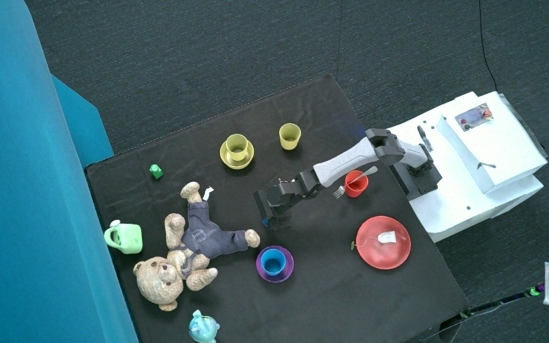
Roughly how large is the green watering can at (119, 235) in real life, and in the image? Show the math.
Physical size ≈ 12.5 cm
Opposite edges: (104, 232), (142, 241)
Size in pixels = √((142 − 104)² + (241 − 232)²) = 39 px
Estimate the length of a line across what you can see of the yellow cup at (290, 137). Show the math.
Physical size ≈ 9.6 cm
Opposite edges: (290, 123), (290, 149)
Size in pixels = 149 − 123 = 26 px
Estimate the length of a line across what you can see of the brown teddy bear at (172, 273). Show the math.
Physical size ≈ 30.5 cm
Opposite edges: (150, 300), (214, 223)
Size in pixels = √((214 − 150)² + (300 − 223)²) = 100 px
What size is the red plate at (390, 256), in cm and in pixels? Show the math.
Physical size ≈ 17.9 cm
Opposite edges: (363, 223), (402, 262)
Size in pixels = √((402 − 363)² + (262 − 223)²) = 55 px
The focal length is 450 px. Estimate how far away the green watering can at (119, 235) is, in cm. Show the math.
Distance from the camera = focal length × physical size ÷ size in pixels = 450 × 12.5 ÷ 39 = 144.2 cm
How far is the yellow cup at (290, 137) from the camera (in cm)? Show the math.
Distance from the camera = focal length × physical size ÷ size in pixels = 450 × 9.6 ÷ 26 = 166.2 cm
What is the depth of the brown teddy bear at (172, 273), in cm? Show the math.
Distance from the camera = focal length × physical size ÷ size in pixels = 450 × 30.5 ÷ 100 = 137.2 cm
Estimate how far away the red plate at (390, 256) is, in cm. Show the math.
Distance from the camera = focal length × physical size ÷ size in pixels = 450 × 17.9 ÷ 55 = 146.5 cm
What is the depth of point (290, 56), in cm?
254.6
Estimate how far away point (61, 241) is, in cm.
84.2
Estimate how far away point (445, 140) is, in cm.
185.6
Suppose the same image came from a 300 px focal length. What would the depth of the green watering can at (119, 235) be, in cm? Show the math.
Distance from the camera = focal length × physical size ÷ size in pixels = 300 × 12.5 ÷ 39 = 96.2 cm
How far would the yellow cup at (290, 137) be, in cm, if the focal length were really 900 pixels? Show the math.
Distance from the camera = focal length × physical size ÷ size in pixels = 900 × 9.6 ÷ 26 = 332.3 cm
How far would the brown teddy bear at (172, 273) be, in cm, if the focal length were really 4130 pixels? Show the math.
Distance from the camera = focal length × physical size ÷ size in pixels = 4130 × 30.5 ÷ 100 = 1259.7 cm
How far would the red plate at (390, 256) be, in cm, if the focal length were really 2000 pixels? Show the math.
Distance from the camera = focal length × physical size ÷ size in pixels = 2000 × 17.9 ÷ 55 = 650.9 cm
